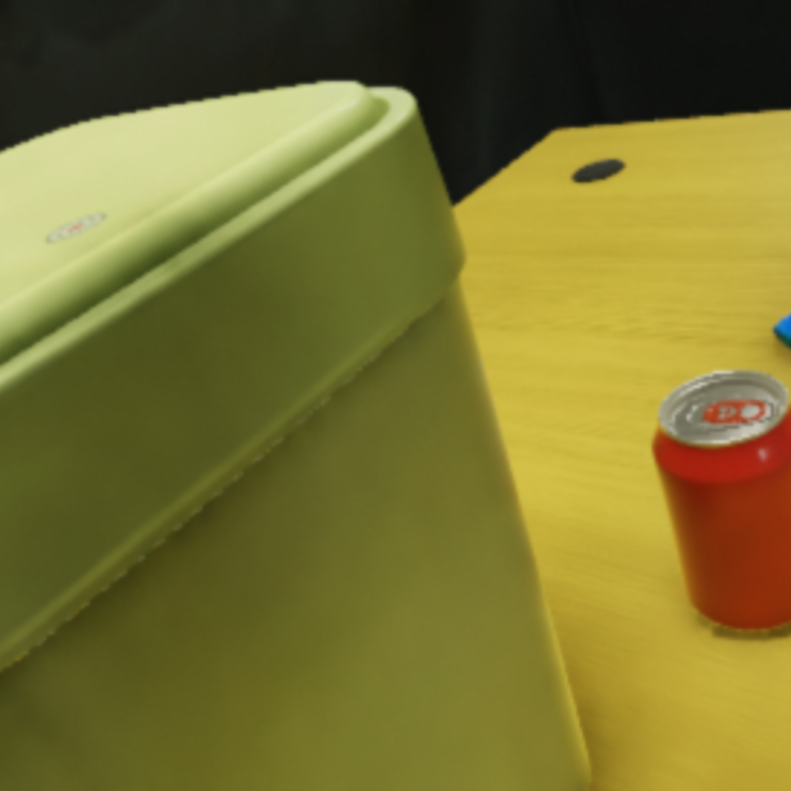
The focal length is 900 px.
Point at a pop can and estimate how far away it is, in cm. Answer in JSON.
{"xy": [731, 488], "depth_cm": 36.7}
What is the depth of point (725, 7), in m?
1.304
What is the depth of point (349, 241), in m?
0.211
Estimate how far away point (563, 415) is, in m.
0.620
